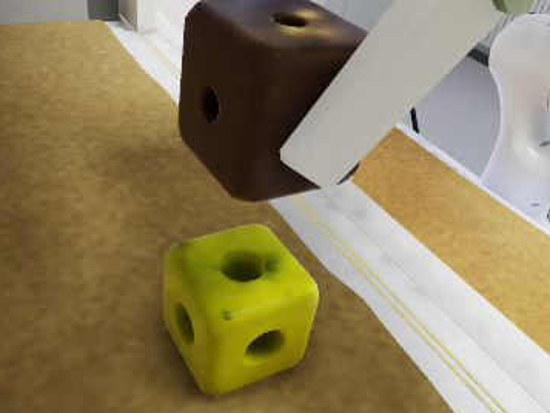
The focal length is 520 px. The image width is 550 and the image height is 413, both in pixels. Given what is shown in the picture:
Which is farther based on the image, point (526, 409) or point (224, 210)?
point (224, 210)

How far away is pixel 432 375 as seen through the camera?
181mm

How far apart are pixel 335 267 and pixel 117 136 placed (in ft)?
0.46

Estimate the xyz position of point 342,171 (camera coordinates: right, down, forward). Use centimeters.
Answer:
(1.5, -0.8, 12.4)

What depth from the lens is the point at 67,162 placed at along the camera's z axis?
253 mm

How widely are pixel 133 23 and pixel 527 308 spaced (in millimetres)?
493

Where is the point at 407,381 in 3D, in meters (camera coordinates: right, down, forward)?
(0.044, 0.059, 0.175)

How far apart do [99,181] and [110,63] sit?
0.468ft

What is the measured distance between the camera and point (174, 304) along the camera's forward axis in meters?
0.16

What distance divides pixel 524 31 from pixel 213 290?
0.74 meters

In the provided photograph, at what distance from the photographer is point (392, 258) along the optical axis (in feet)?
0.76

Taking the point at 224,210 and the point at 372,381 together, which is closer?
the point at 372,381

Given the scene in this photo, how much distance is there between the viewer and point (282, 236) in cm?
22.9

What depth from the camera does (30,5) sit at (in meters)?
0.39

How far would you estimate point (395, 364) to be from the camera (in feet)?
0.59

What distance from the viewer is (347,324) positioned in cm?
19.2
